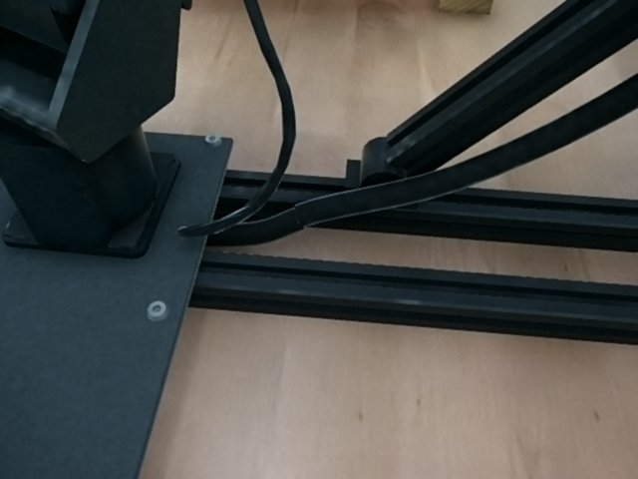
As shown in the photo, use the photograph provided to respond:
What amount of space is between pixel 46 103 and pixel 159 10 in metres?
0.050

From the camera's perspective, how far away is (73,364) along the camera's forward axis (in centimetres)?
21.1

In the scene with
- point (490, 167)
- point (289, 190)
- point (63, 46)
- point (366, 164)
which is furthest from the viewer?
point (289, 190)

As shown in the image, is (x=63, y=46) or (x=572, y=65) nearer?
(x=63, y=46)

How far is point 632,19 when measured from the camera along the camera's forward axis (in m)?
0.195

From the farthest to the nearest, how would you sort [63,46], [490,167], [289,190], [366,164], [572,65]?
1. [289,190]
2. [366,164]
3. [490,167]
4. [572,65]
5. [63,46]

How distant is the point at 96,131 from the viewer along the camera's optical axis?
191mm

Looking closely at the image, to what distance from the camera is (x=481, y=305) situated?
238 millimetres

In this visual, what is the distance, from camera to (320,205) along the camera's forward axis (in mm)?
258

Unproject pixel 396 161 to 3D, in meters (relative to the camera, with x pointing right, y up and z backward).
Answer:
(0.035, 0.035, -0.250)

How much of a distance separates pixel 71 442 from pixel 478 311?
165 mm

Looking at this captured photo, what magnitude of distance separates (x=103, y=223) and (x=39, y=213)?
0.081ft

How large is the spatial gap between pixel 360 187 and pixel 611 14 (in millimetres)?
119

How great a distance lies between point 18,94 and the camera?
0.183 meters

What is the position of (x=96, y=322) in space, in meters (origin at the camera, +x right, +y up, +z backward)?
(-0.089, -0.033, -0.222)

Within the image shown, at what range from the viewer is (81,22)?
0.173 metres

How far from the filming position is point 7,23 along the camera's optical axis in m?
0.195

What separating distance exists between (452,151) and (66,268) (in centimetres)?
17.4

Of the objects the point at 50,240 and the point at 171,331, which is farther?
the point at 50,240

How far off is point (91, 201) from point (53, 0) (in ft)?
0.260

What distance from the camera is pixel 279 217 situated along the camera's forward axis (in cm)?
26.6

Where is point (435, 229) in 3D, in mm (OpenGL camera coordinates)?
(59, 5, -283)
